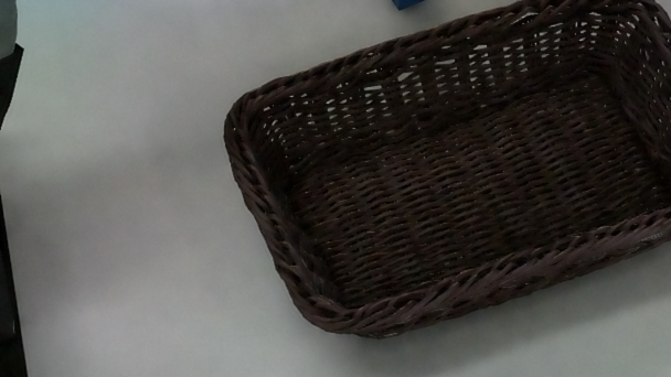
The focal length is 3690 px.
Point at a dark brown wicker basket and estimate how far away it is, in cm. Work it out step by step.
Position in the image: (296, 260)
Edge pixels: (440, 24), (530, 294)
Size in the image = sqrt((530 - 440)^2 + (294 - 24)^2) = 285 px
Real size ≈ 18.8 cm
Depth = focal length * real size / size in the image = 3690 * 18.8 / 285 = 243.4 cm
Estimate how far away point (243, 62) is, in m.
2.42
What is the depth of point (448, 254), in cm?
232.0
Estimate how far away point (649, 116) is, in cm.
236.7
